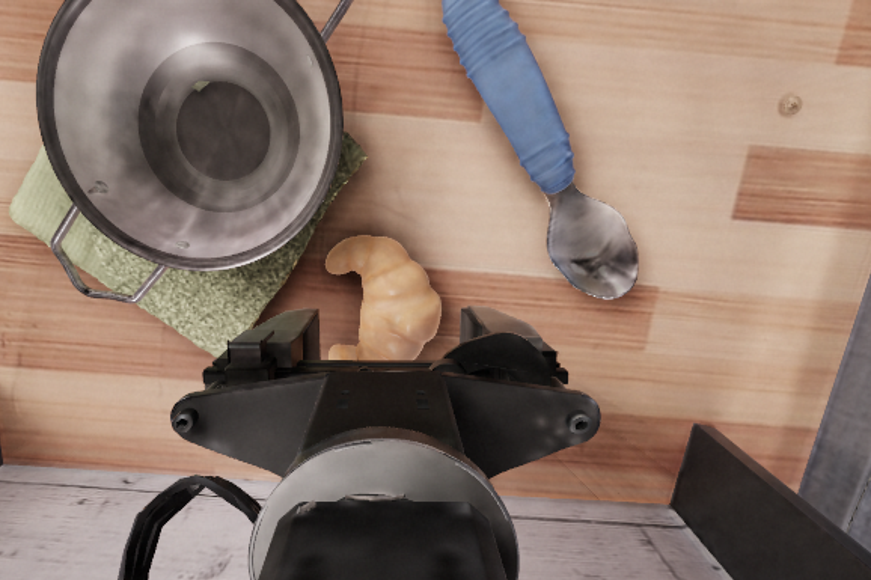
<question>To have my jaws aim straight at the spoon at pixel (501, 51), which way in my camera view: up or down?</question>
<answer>up</answer>
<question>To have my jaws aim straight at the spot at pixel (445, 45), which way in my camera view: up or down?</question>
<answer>up</answer>
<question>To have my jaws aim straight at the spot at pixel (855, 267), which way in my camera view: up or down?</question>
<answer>up</answer>
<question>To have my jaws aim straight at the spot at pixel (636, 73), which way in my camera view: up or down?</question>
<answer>up</answer>
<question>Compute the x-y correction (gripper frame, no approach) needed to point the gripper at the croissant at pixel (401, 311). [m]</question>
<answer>0.006 to the right; 0.008 up</answer>
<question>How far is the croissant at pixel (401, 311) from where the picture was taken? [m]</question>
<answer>0.176</answer>
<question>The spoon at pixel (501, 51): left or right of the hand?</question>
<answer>right</answer>
